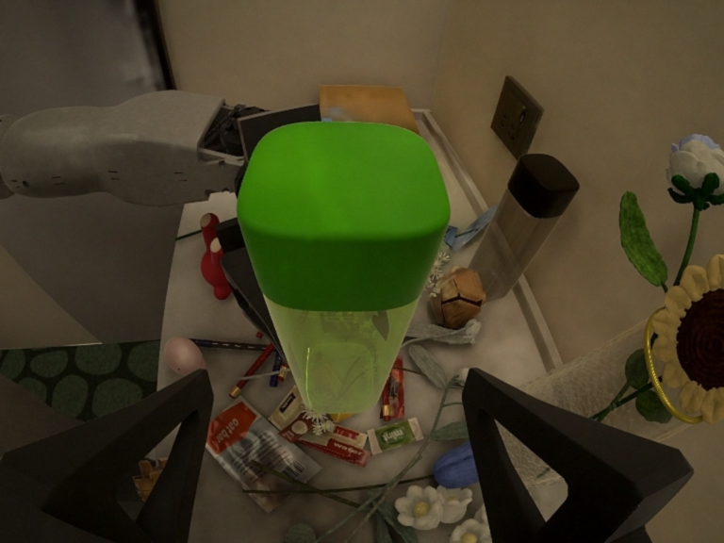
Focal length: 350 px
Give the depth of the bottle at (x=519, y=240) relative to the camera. 12.9 inches
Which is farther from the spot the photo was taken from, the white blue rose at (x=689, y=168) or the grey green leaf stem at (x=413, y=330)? the grey green leaf stem
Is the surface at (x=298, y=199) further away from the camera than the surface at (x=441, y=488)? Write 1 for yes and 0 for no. 0
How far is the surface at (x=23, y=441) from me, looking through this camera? 9.2 inches
